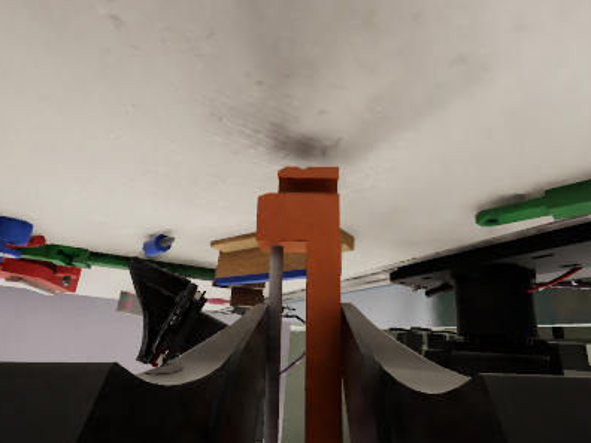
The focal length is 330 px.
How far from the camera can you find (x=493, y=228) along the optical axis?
0.237 meters

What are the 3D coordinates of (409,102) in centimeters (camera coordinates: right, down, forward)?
(4.4, -4.6, 13.0)

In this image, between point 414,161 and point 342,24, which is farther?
point 414,161

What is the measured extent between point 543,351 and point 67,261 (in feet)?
1.607

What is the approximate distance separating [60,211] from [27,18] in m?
0.202

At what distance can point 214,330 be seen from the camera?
38.6cm

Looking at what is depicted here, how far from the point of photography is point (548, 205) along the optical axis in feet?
0.578

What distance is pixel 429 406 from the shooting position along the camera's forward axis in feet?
0.144

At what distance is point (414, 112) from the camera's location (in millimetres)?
135

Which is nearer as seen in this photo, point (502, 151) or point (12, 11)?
point (12, 11)

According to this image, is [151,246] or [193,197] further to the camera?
[151,246]

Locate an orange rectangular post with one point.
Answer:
[300, 202]

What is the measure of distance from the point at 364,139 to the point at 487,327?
0.669 feet

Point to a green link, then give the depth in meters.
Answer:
[557, 202], 0.174 meters

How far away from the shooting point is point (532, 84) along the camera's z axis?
11.7 centimetres

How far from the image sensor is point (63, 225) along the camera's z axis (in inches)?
12.20

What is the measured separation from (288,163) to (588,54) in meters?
0.122

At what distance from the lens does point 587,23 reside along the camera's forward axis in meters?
0.096

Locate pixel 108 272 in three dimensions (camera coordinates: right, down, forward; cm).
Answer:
(-29.3, 8.2, 51.3)

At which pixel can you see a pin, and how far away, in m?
(157,245), 0.302 m
